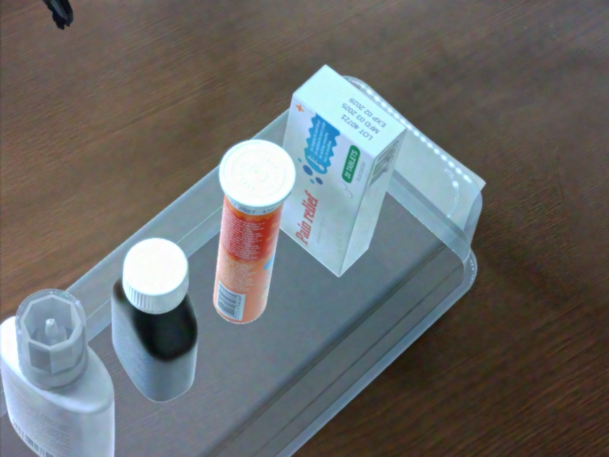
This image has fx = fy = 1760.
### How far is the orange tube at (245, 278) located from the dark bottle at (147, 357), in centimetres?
6.4

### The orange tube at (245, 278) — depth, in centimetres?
85.8

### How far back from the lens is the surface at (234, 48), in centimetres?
110.2

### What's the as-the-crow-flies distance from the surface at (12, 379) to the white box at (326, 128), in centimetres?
18.6

